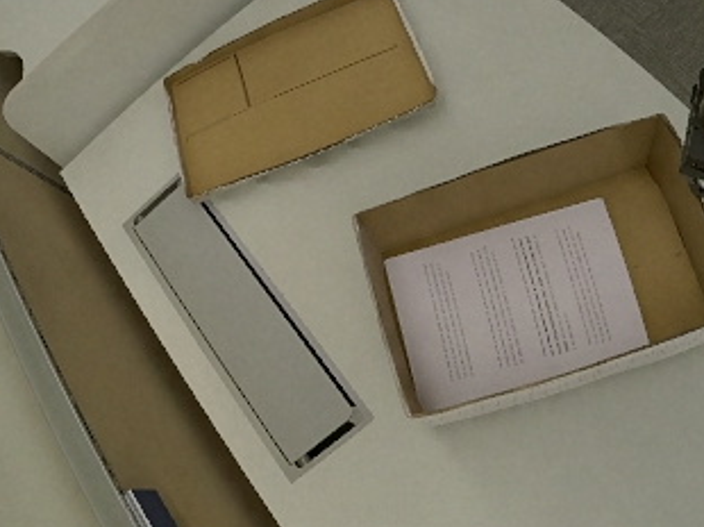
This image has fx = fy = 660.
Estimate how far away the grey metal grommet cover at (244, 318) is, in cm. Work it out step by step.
Actual size ≈ 10.4 cm
Edges: (211, 342), (270, 300)
Apparent size = sqrt((270 - 211)^2 + (342 - 300)^2) = 72 px
Distance from the camera = focal length * actual size / apparent size = 660 * 10.4 / 72 = 95.3 cm
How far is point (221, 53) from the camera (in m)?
1.019
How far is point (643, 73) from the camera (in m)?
0.786
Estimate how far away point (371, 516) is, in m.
0.809
